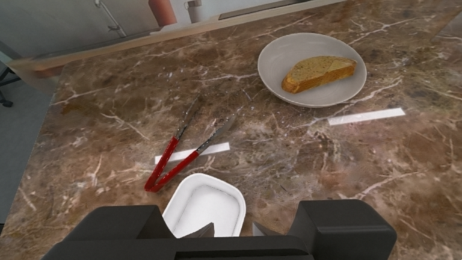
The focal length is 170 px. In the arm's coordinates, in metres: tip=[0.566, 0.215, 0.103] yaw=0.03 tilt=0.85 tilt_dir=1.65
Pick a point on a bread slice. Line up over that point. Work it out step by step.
Bread slice: pixel (302, 73)
Spot straight below the gripper: (239, 222)
Offset right in the image ≈ 0.165 m
Offset up in the image ≈ 0.307 m
Image right, in the arm's axes = (cos(yaw), sin(yaw)) = (cos(0.03), sin(0.03)) = (1.000, 0.030)
Image up, in the arm's axes = (-sin(yaw), cos(yaw)) = (-0.030, 1.000)
Move = offset right * image right + offset up * image up = 0.165 * (1.000, 0.030) + 0.307 * (-0.030, 1.000) = (0.156, 0.312) m
Goal = tip + move = (0.566, 0.215) + (0.156, 0.312) = (0.722, 0.527) m
Length of the move = sqrt(0.156^2 + 0.312^2) = 0.349 m
Lined up to begin with (within 0.02 m)? 0.349 >= 0.02, so no
